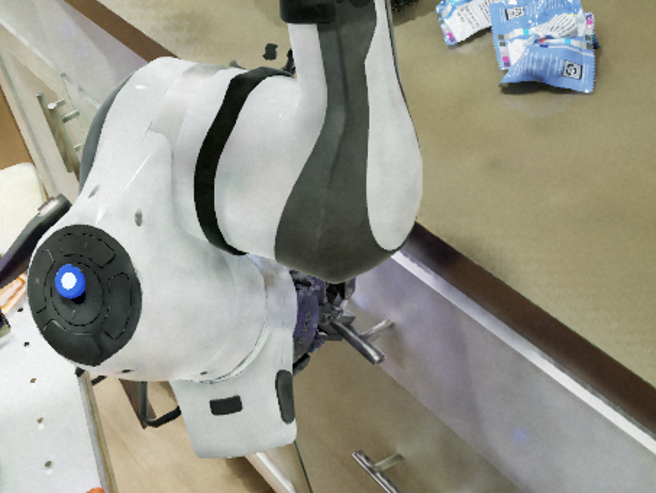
1. Compute the depth of pixel [380, 260] in camera coordinates. (in inches)
Somewhere near 23.7 inches.
2. Tell me the distance from the camera to pixel [154, 57]. (in inches)
Roughly 42.5 inches.
3. How much distance lies between pixel [104, 492] and pixel [216, 129], point to point? (in inches)
Approximately 9.4 inches.
4. Which one is closer to the lens, pixel [104, 492] or pixel [216, 129], in this image?
Pixel [216, 129] sits closer.
5. Camera distance of pixel [116, 225]? (in inches)
22.6 inches.
